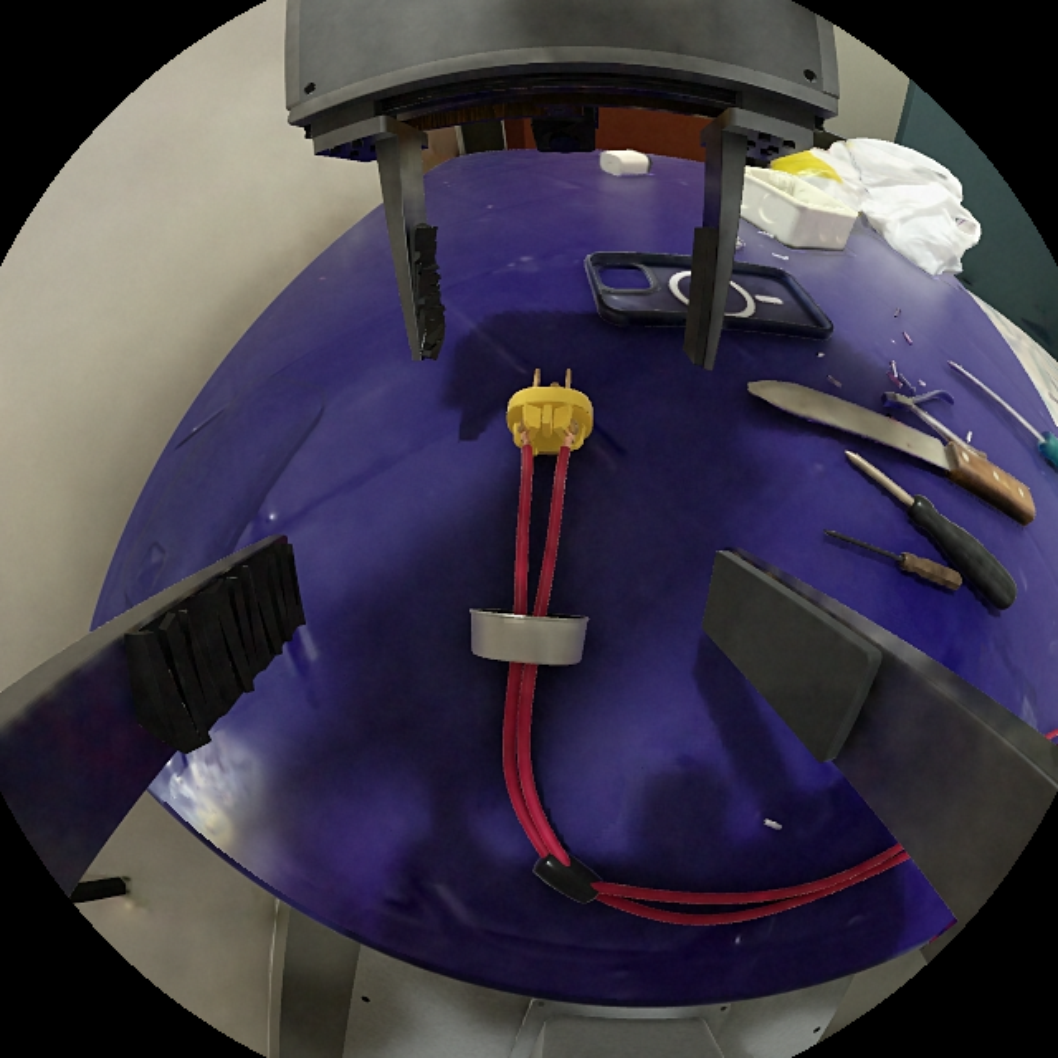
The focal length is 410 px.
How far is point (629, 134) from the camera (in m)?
0.73
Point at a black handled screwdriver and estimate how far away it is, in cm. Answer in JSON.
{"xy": [949, 533], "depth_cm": 11.5}
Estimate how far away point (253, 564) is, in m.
0.06
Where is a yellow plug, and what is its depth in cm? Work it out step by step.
Pixel: (544, 412)
Edge pixels: (507, 411), (593, 411)
Span in pixels = 593 - 507 = 86 px
Physical span ~ 3.2 cm
Depth = focal length * physical span / span in pixels = 410 * 3.2 / 86 = 15.3 cm
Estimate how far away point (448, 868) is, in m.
0.10
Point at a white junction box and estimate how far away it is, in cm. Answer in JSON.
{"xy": [781, 209], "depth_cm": 22.4}
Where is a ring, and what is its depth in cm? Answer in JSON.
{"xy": [543, 632], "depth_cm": 10.6}
